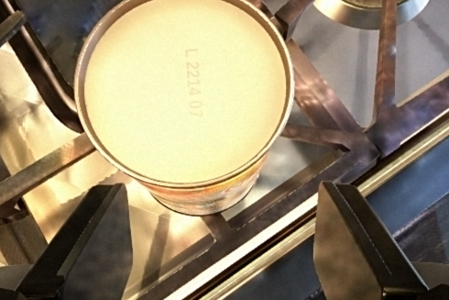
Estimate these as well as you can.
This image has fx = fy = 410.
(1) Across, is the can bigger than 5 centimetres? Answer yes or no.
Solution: Yes
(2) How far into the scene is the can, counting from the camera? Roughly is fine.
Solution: Approximately 14 centimetres
